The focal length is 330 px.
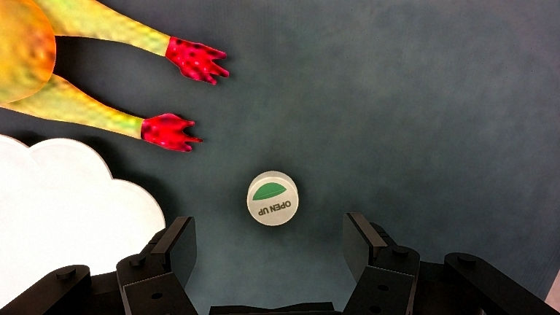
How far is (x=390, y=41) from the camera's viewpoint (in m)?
0.195

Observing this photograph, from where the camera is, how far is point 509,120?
20.5 cm

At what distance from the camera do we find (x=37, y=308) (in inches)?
3.18

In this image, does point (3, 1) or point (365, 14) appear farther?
point (365, 14)

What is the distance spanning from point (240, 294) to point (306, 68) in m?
0.155

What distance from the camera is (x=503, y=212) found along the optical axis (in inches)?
8.53

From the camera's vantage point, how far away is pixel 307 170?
20.9cm

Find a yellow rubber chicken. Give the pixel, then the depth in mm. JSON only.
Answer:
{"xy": [28, 91], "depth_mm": 158}

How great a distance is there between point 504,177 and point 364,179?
0.090 metres

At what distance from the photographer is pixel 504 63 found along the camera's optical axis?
7.83 inches

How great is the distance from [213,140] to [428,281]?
0.144m

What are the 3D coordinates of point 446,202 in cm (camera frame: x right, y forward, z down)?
(10.8, 21.4, 2.9)

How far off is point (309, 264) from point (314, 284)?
15 millimetres

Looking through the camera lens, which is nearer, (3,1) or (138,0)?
(3,1)

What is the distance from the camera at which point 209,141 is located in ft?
0.670

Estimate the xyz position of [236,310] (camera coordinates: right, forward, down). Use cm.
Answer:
(-1.1, 8.2, 3.8)

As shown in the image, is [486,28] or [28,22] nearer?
[28,22]

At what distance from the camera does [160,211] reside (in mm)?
189
